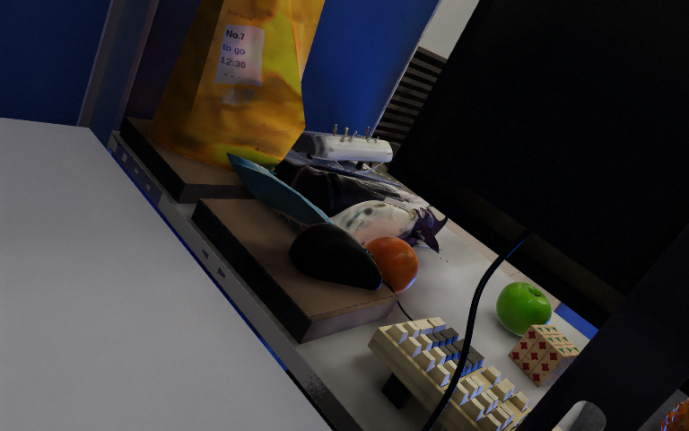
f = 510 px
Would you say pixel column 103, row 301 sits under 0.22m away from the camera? no
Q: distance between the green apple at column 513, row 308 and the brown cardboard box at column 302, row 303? roughly 0.369m
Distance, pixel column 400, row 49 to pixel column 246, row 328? roughly 0.764m
